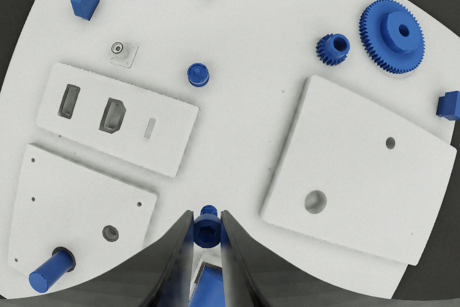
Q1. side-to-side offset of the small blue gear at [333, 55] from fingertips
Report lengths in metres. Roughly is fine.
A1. right: 0.09

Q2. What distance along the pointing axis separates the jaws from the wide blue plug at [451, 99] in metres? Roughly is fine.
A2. 0.09

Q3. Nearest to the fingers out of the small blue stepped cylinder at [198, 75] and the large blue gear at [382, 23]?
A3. small blue stepped cylinder

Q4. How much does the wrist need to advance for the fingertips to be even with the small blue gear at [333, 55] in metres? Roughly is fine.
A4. 0.11

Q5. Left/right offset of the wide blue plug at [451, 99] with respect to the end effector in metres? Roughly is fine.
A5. right: 0.20

